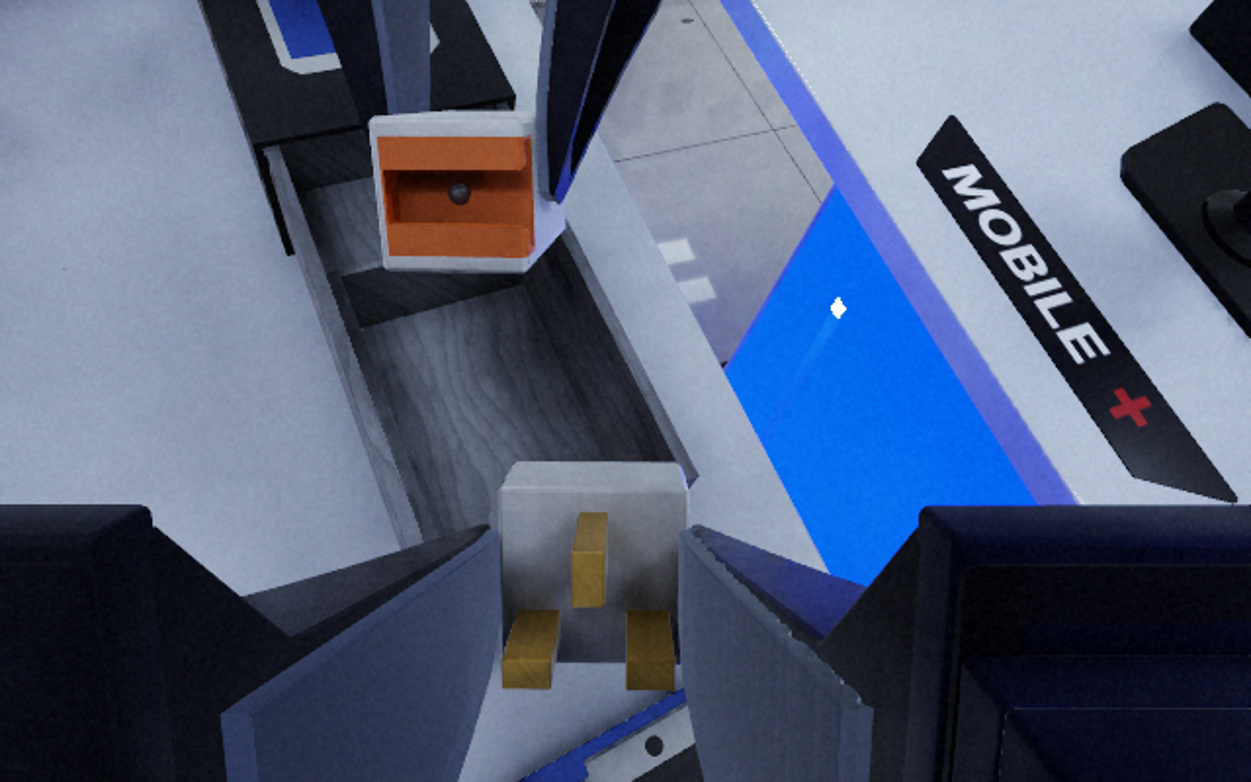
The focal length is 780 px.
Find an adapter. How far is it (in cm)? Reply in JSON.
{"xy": [434, 208], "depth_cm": 14.0}
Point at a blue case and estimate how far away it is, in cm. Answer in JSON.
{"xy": [573, 769], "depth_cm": 17.7}
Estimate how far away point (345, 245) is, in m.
0.216
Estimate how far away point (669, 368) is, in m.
0.248
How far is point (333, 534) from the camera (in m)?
0.205
